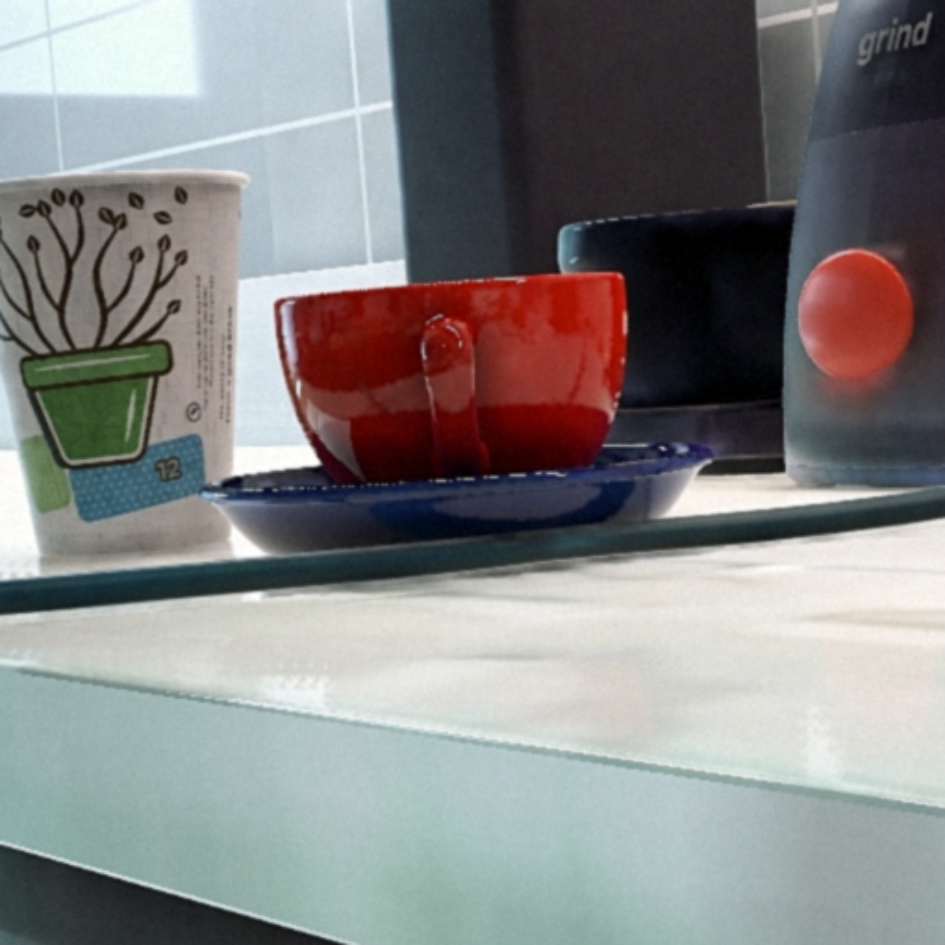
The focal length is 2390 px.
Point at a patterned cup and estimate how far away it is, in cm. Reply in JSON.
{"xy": [88, 264], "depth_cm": 70.1}
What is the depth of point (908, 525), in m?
0.64
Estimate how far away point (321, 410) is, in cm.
60.6
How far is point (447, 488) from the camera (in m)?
0.57
